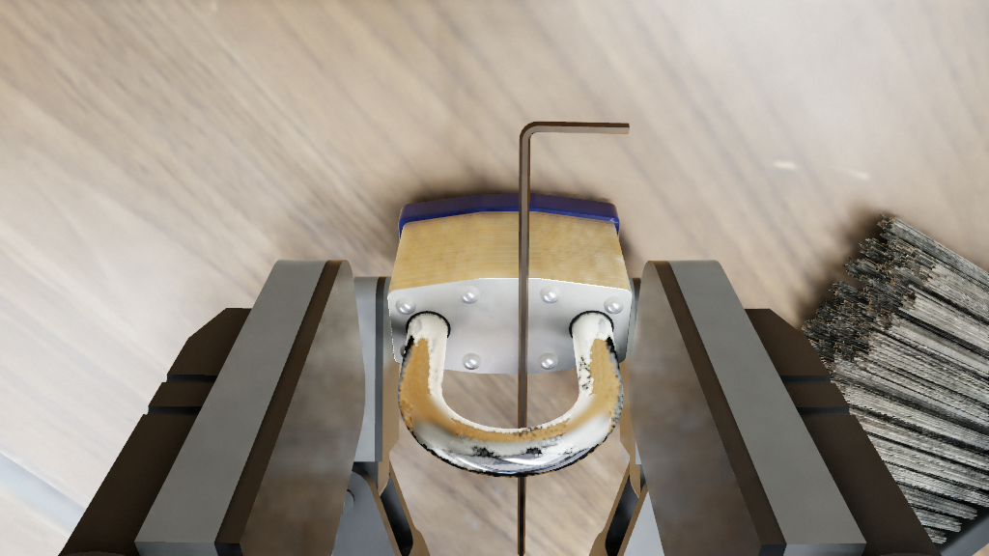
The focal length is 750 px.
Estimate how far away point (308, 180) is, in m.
0.178
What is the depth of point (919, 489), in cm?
20.7
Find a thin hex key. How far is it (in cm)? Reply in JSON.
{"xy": [529, 132], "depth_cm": 12.9}
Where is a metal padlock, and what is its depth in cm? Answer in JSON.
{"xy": [477, 243], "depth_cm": 16.0}
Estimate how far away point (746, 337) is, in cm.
6.4
